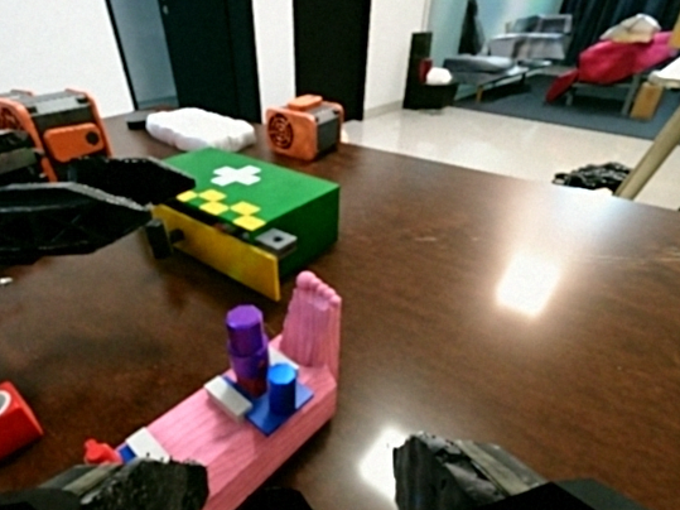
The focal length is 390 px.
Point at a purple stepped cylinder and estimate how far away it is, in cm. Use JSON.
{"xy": [246, 351], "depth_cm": 16.4}
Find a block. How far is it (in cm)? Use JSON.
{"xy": [3, 426], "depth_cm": 19.3}
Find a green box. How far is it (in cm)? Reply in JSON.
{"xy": [240, 200], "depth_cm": 32.0}
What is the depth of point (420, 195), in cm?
47.0
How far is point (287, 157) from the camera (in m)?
0.58
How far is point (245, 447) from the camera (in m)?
0.17
